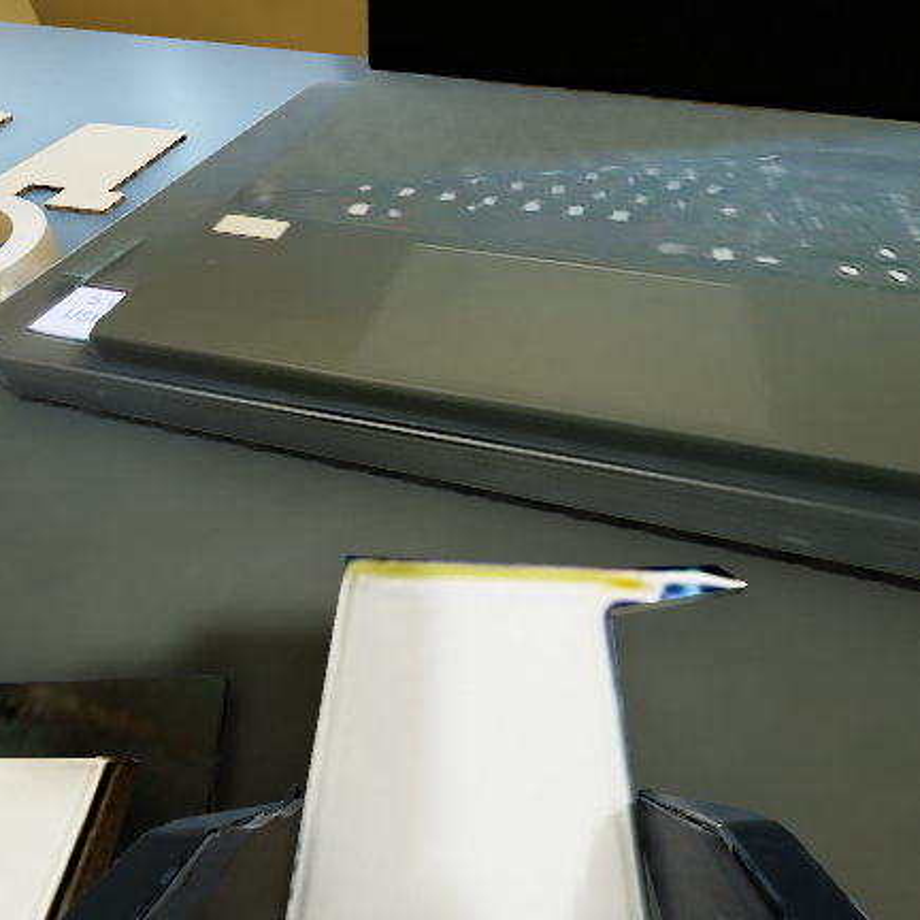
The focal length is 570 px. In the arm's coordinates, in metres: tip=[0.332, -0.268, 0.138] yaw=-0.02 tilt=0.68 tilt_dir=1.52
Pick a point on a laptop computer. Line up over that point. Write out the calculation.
Laptop computer: at (665, 267)
Where the gripper would land: (466, 851)
Error right in the picture ~ 0.070 m
Error up in the picture ~ 0.171 m
Picture right, in the arm's axes = (cos(yaw), sin(yaw)) = (cos(-0.02), sin(-0.02)) = (1.000, -0.020)
Picture up, in the arm's axes = (-sin(yaw), cos(yaw)) = (0.020, 1.000)
Move = error right * picture right + error up * picture up = 0.070 * (1.000, -0.020) + 0.171 * (0.020, 1.000) = (0.073, 0.170) m
New position = tip + move = (0.332, -0.268) + (0.073, 0.170) = (0.405, -0.098) m
Length of the move = sqrt(0.073**2 + 0.170**2) = 0.185 m
Lined up to begin with (within 0.02 m)? 0.185 >= 0.02, so no
